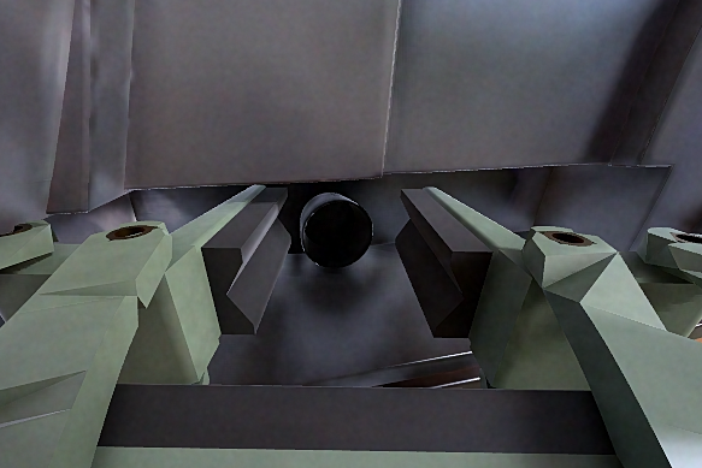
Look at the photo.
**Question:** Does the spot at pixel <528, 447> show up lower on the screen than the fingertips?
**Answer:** yes

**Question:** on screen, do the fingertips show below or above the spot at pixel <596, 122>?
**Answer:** below

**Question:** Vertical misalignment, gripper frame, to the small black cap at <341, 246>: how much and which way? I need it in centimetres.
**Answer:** 2.0 down

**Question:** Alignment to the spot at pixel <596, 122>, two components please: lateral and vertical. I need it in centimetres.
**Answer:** 8.8 to the right and 3.1 up

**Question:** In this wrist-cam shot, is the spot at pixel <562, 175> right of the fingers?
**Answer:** yes

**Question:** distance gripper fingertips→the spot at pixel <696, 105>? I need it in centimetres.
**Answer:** 12.3

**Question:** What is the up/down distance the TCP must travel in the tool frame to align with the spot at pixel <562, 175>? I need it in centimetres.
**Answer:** 0.7 up

